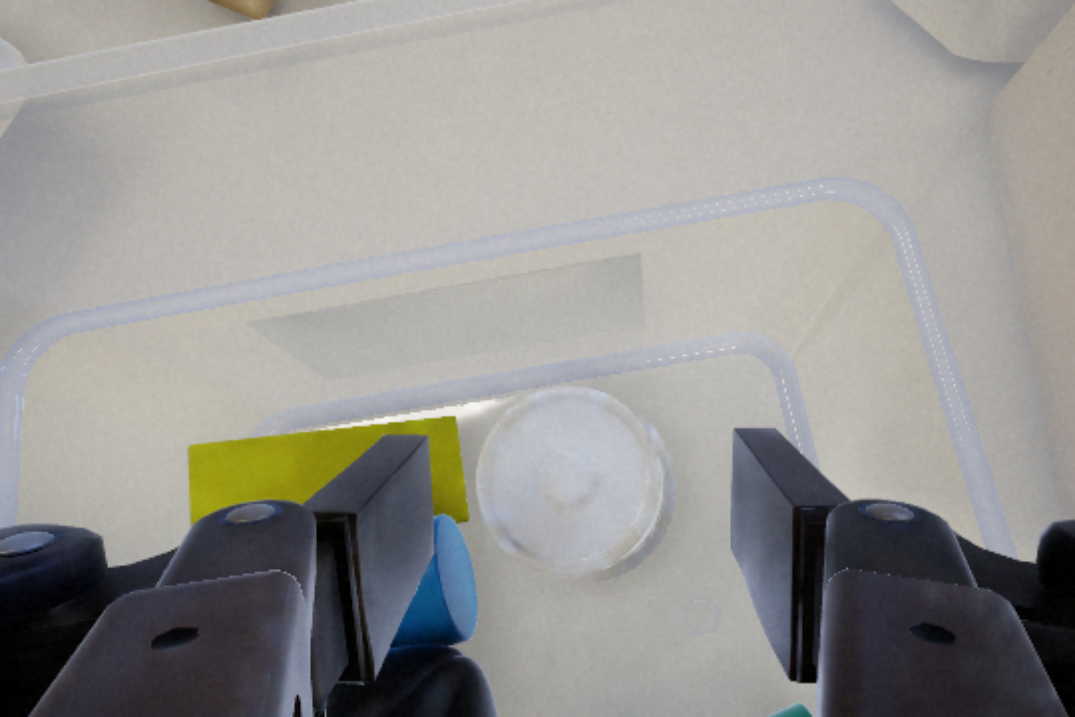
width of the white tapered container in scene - 3.7 cm.
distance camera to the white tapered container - 12.9 cm.
